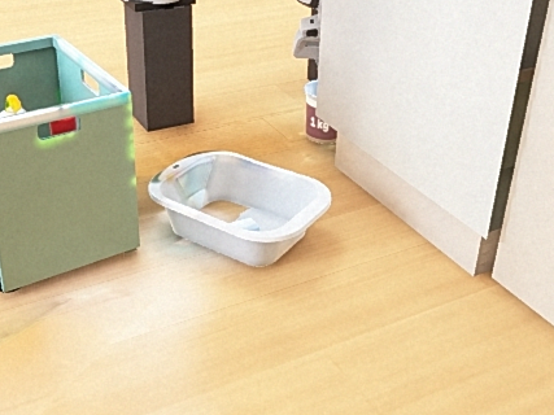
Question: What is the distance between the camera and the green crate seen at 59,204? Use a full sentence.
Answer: The distance from the camera to the green crate seen at 59,204 comes out to 1.52 metres.

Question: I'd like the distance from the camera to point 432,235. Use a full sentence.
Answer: Point 432,235 sits 1.76 metres from the camera.

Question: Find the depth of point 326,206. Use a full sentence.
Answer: From the viewpoint of this photo, point 326,206 is 1.68 metres away.

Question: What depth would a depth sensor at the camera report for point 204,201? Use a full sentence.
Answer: From where the picture was taken, point 204,201 is about 1.87 metres away.

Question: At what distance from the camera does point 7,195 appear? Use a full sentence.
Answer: In camera coordinates, point 7,195 has a depth of 1.45 metres.

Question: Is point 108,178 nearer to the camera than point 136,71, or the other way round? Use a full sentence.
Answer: Of point 136,71 and point 108,178, the lower depth value goes to point 108,178.

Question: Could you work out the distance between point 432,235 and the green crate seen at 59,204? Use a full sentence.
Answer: Between point 432,235 and the green crate seen at 59,204, the distance is 0.80 metres.

